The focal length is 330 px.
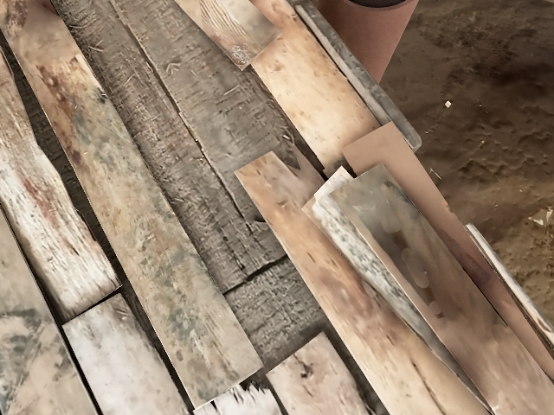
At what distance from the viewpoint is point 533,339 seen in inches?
12.60

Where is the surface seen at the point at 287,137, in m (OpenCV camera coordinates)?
(0.013, -0.082, 0.394)

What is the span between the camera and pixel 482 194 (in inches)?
50.93

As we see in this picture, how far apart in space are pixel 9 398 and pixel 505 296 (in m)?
0.500

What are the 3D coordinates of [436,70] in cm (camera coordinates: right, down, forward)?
(68.1, -58.5, 142.2)

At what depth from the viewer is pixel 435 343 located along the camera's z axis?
0.319 metres

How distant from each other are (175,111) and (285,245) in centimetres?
21.6

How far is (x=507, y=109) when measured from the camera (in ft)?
4.477

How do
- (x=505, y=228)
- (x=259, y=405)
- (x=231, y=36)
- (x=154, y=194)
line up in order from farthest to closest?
(x=505, y=228) > (x=231, y=36) > (x=154, y=194) > (x=259, y=405)

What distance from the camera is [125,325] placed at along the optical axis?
34.8 centimetres

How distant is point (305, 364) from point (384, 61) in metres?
0.605

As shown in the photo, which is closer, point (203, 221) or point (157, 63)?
point (203, 221)

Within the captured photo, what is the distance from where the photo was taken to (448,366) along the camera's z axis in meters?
0.314

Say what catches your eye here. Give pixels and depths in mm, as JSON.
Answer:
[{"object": "wooden plank", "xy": [224, 28], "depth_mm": 417}, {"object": "knotty plank", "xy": [335, 390], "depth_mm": 328}, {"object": "white plank", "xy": [144, 384], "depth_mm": 334}, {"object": "stained plank", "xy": [196, 356], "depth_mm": 329}]

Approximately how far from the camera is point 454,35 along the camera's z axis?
145.4cm

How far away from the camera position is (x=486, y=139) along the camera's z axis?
1341mm

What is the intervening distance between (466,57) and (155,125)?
1.504m

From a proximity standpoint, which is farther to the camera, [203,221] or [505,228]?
[505,228]
